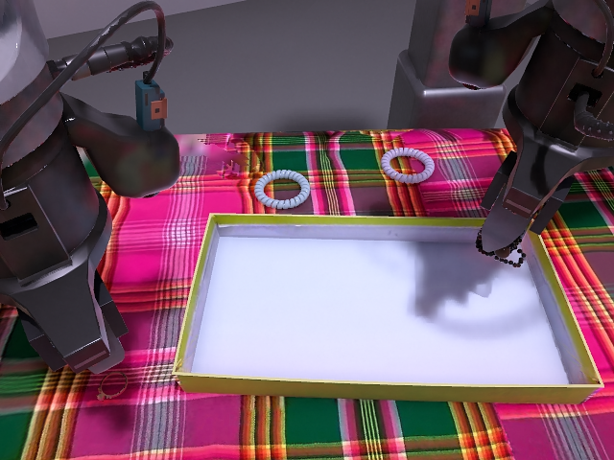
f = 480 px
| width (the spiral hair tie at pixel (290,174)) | 56 mm |
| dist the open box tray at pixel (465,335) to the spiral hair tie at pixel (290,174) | 233 mm |
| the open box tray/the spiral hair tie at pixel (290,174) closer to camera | the open box tray |
